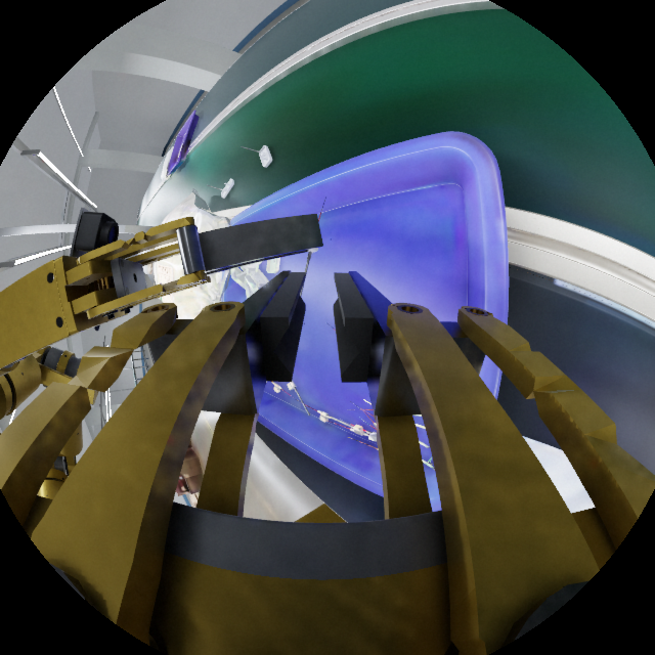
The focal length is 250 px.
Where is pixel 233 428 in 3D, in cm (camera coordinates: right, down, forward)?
(-2.3, 2.4, 5.4)

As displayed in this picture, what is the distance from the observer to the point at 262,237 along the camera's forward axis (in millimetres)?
133

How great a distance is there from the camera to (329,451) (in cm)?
21.0

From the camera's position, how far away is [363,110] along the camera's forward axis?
20.5 cm

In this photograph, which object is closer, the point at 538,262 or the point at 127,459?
the point at 127,459

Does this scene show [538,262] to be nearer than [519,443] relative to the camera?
No

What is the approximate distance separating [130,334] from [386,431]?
6.0 centimetres

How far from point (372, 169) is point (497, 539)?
0.202m

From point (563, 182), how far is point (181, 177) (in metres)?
1.184

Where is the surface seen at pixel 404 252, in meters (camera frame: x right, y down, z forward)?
(0.058, -0.056, 0.176)

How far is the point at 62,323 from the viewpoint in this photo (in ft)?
0.244

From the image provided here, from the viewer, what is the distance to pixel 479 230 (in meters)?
0.117

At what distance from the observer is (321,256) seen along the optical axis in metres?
0.236

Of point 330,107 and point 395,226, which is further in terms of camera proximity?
point 330,107

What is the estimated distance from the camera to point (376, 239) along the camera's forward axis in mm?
193

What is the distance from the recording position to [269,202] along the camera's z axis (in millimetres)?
246

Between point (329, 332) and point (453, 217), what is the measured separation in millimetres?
147

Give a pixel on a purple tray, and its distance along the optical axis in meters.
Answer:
(190, 130), 0.694 meters
